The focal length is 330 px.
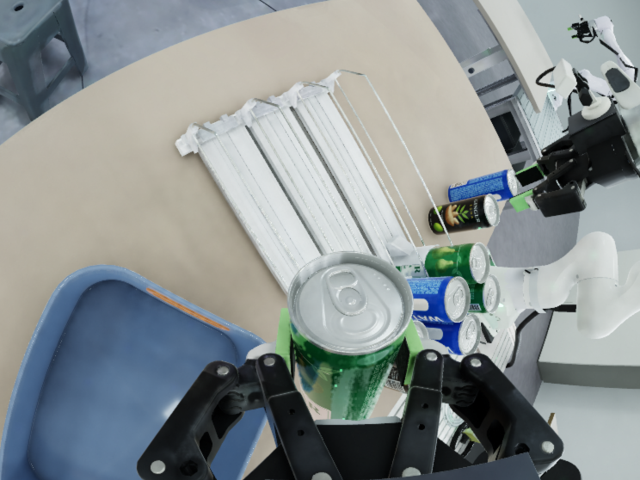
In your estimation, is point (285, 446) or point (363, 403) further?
point (363, 403)

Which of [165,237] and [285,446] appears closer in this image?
[285,446]

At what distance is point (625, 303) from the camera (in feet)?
1.548

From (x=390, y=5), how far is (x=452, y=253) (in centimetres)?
58.6

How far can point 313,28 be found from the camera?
1.497 feet

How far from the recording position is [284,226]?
377 millimetres

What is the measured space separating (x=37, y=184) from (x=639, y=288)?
100.6cm

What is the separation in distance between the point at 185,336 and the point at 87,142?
0.230 metres

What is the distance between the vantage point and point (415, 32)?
62.7 centimetres

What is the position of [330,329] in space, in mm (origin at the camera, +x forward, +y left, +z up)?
(123, -4, -34)

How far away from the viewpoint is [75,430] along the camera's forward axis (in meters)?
0.221

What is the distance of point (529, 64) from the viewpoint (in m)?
1.216

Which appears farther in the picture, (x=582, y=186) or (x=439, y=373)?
(x=582, y=186)

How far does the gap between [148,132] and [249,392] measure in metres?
0.306

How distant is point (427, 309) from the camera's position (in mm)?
340

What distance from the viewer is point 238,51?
379mm

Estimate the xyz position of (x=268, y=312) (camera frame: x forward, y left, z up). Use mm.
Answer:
(365, 59, -84)
